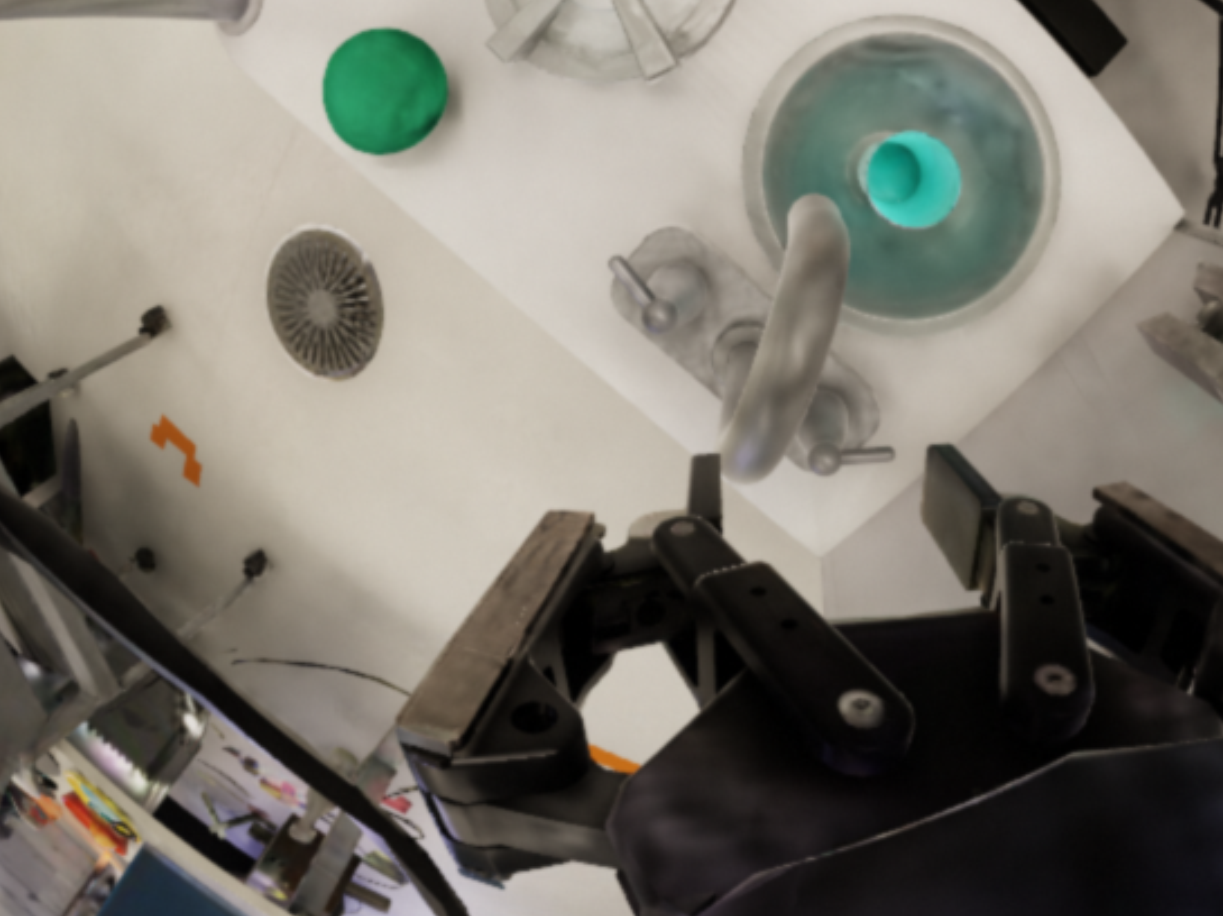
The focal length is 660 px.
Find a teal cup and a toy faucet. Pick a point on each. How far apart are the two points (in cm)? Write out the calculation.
Teal cup: at (907, 160), depth ≈ 34.8 cm
Toy faucet: at (797, 337), depth ≈ 17.6 cm
Gap across the image ≈ 16.1 cm
Depth gap = 34.8 - 17.6 = 17.2 cm
Straight-line distance = sqrt(gap across the image^2 + depth gap^2) = sqrt(16.1^2 + 17.2^2) = 23.6 cm
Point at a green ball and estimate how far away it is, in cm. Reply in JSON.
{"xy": [398, 84], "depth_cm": 26.0}
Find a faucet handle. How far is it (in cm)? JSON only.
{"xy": [817, 432], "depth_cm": 31.0}
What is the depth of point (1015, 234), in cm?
31.4
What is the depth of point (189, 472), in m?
1.07
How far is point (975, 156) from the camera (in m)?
0.33
